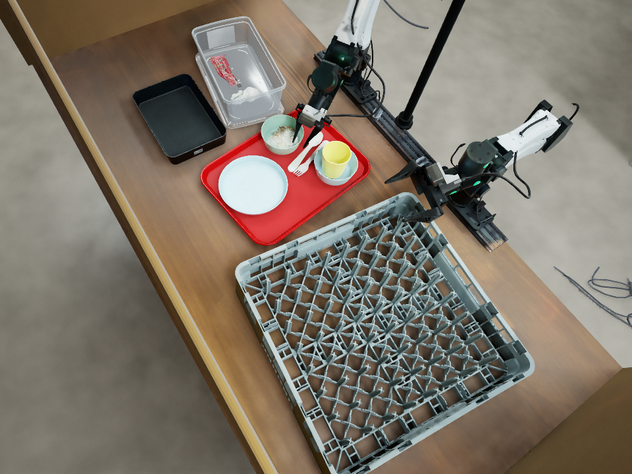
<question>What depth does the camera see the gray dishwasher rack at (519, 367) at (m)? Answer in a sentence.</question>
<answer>The camera is 1.02 m from the gray dishwasher rack at (519, 367).</answer>
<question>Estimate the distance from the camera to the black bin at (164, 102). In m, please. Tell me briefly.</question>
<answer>Around 1.31 m.</answer>
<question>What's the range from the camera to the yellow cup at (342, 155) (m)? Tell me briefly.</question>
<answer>It's roughly 1.24 m from the lens.</answer>
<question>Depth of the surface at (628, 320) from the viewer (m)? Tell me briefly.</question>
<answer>That's 2.02 m.</answer>
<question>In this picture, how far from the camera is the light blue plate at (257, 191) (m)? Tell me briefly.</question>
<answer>Around 1.21 m.</answer>
